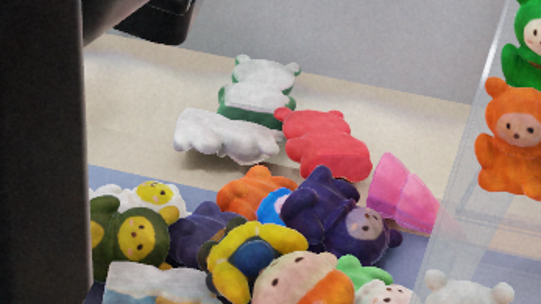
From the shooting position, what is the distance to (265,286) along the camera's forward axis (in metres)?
1.059

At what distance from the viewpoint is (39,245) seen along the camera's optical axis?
53.0 cm

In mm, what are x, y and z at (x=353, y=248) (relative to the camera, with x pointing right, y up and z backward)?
(38, -45, -1119)

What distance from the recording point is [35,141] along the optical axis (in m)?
0.516

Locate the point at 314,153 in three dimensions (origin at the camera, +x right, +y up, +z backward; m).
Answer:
(0.021, -0.001, -1.176)

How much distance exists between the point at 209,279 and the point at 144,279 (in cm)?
3.2

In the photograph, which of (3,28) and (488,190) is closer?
(3,28)

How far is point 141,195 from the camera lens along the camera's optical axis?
1.152 metres

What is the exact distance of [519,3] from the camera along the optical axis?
1.077 m

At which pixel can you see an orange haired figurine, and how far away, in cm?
(321, 293), 105.7 cm

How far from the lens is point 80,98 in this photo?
532 millimetres

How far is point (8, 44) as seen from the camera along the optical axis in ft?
1.625

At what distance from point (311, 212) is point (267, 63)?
0.150m

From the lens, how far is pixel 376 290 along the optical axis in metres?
1.086

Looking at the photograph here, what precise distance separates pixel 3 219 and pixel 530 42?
1.928 ft

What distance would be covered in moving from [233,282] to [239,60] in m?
0.217
